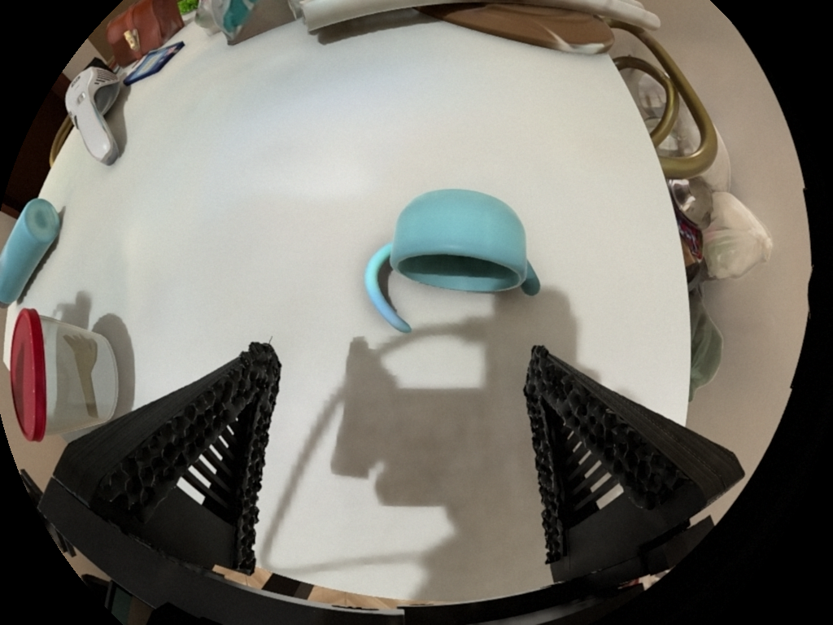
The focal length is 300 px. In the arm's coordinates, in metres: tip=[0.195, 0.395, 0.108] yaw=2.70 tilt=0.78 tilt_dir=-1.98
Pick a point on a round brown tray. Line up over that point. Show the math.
Round brown tray: at (558, 26)
Spot straight below the gripper: (405, 361)
Offset right in the image ≈ 0.168 m
Offset up in the image ≈ 0.364 m
Image right, in the arm's axes = (cos(yaw), sin(yaw)) = (cos(2.70), sin(2.70)) = (-0.904, 0.427)
Image up, in the arm's axes = (-sin(yaw), cos(yaw)) = (-0.427, -0.904)
Move = offset right × image right + offset up × image up = 0.168 × (-0.904, 0.427) + 0.364 × (-0.427, -0.904) = (-0.307, -0.257) m
Goal = tip + move = (0.195, 0.395) + (-0.307, -0.257) = (-0.112, 0.138) m
Length of the move = √((-0.307)² + (-0.257)²) = 0.400 m
Lined up before moving (within 0.02 m)? 0.400 ≥ 0.02, so no
